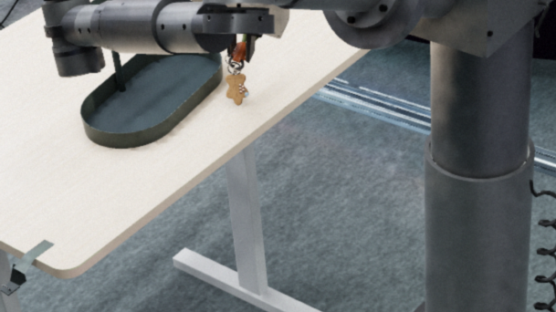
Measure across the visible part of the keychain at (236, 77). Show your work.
True size ≈ 9.7 cm
Edges: (235, 47), (237, 105)
Size in pixels = √((237 − 235)² + (105 − 47)²) = 58 px
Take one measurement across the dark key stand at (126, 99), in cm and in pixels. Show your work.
True size ≈ 19.1 cm
Edges: (85, 98), (201, 101)
Size in pixels = √((201 − 85)² + (101 − 98)²) = 116 px
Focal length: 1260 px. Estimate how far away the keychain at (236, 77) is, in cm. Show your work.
Distance = focal length × true size ÷ size in pixels = 1260 × 9.7 ÷ 58 = 210.7 cm
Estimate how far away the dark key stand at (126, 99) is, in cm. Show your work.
Distance = focal length × true size ÷ size in pixels = 1260 × 19.1 ÷ 116 = 207.5 cm
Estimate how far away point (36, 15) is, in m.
2.370
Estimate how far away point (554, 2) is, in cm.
331.2
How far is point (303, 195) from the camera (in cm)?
311.1
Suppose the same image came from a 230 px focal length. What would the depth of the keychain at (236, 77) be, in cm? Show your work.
Distance = focal length × true size ÷ size in pixels = 230 × 9.7 ÷ 58 = 38.5 cm
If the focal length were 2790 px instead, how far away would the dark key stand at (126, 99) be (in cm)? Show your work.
Distance = focal length × true size ÷ size in pixels = 2790 × 19.1 ÷ 116 = 459.4 cm
